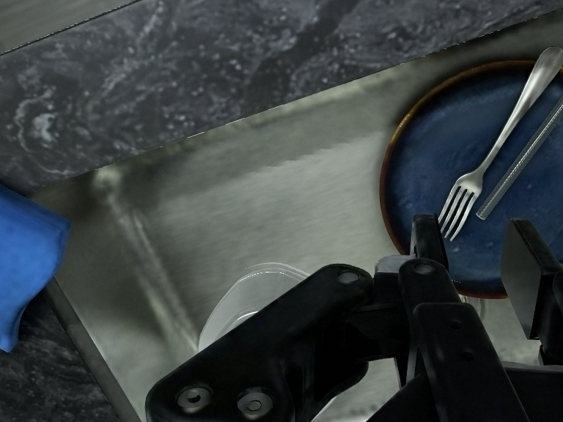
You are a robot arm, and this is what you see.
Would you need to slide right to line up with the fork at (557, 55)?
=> Yes
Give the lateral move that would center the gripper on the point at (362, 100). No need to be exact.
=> Left by 2 inches
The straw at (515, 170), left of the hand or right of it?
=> Right
